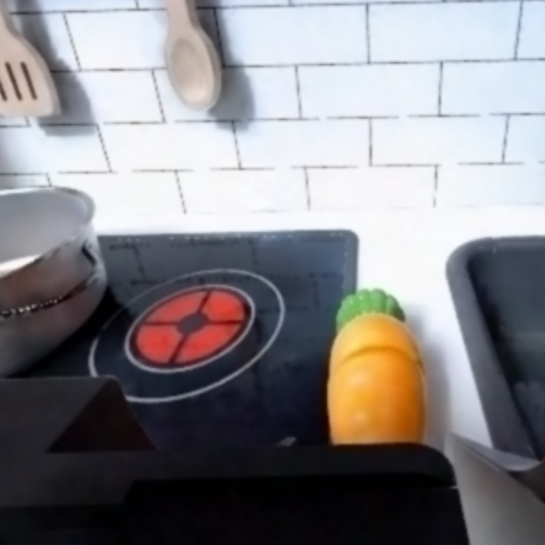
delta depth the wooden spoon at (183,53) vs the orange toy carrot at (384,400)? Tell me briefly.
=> Something like 5 inches.
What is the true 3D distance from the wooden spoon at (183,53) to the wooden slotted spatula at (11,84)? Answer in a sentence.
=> My estimate is 4 inches.
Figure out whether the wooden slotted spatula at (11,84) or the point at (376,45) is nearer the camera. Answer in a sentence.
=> It looks like the point at (376,45) is nearer.
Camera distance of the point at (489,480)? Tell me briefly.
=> About 4 inches from the camera.
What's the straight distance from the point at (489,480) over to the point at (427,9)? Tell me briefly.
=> Best guess: 10 inches.
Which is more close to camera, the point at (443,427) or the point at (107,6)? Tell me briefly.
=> Closer: the point at (443,427)
